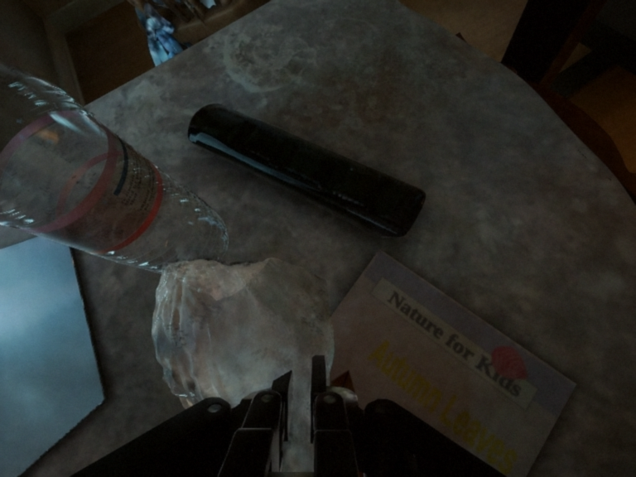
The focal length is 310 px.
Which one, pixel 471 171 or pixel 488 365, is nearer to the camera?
pixel 488 365

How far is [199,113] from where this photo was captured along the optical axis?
28.2 centimetres

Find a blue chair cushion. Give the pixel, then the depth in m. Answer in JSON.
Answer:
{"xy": [153, 27], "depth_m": 0.644}

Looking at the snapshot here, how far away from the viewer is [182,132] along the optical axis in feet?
1.035

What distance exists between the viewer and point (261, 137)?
0.258 m

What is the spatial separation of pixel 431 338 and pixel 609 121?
984mm

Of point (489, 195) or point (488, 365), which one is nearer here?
point (488, 365)

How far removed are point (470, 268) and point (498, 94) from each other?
0.160 metres

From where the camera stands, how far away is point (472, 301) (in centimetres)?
21.7

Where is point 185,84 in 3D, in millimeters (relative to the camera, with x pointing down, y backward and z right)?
(-171, -337, -146)

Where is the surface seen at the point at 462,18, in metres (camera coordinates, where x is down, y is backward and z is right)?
(-0.717, -0.996, 0.471)

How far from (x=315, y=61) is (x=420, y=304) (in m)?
0.261

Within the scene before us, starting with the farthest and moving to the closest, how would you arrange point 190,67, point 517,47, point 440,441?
point 517,47 > point 190,67 > point 440,441

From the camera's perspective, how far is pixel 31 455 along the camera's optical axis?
0.231m

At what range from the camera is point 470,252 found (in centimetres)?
22.8

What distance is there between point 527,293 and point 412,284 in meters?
0.078

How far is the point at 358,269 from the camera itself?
238mm

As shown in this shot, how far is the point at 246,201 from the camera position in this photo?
276mm
